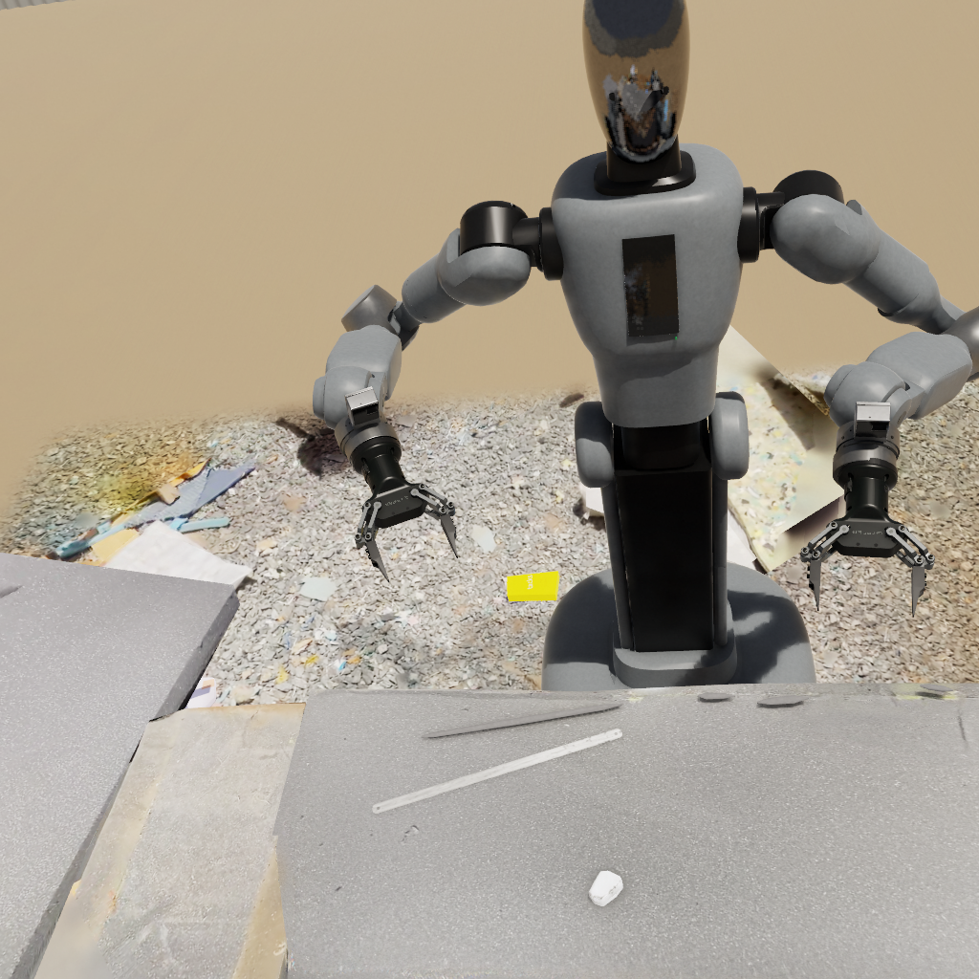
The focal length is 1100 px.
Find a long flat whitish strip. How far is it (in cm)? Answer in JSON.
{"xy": [567, 750], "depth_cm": 129.7}
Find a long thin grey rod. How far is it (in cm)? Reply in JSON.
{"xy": [529, 719], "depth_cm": 133.4}
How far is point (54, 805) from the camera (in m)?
1.622
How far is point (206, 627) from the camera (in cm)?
188.5
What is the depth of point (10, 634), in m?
1.930
